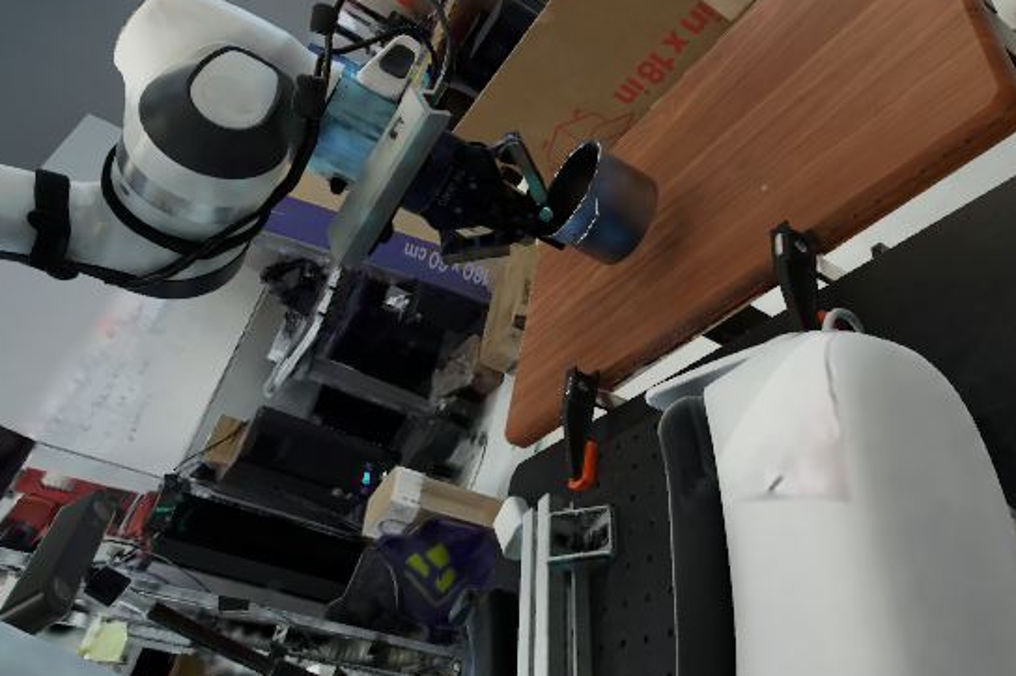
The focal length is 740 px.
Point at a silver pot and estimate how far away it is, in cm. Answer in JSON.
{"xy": [607, 228], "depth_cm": 62.3}
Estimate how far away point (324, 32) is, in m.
0.479
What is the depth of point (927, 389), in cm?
27.3
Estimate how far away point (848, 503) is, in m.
0.227
